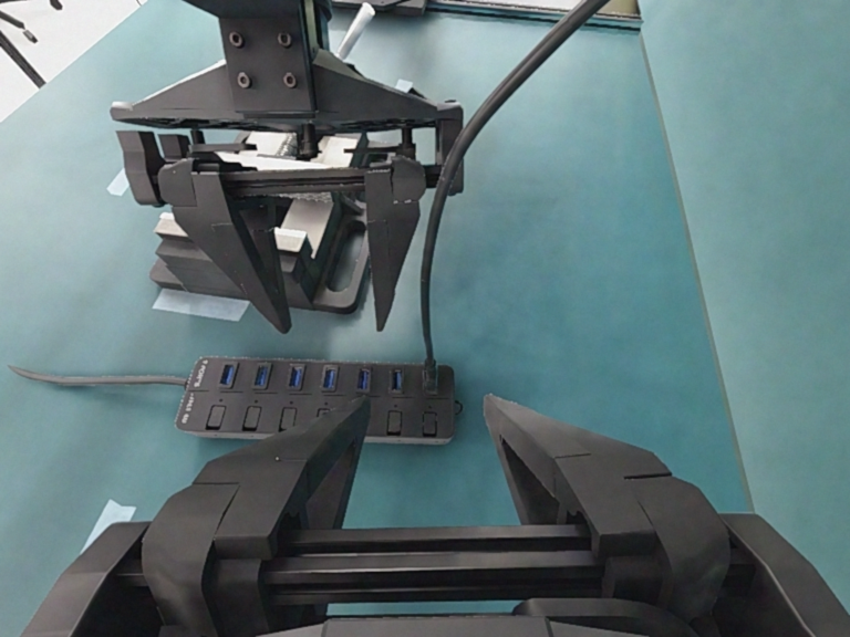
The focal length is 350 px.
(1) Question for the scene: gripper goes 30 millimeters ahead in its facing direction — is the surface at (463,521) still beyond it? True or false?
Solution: False
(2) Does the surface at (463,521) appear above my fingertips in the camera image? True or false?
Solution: False.
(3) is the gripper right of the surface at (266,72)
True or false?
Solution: True
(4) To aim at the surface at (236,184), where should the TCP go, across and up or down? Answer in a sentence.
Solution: For the TCP to aim directly at the surface at (236,184), the required in-plane correction is 88 millimeters to the left and 96 millimeters up.
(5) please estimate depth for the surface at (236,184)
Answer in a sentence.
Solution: Seen from the camera, the surface at (236,184) lies at a depth of 162 millimeters.
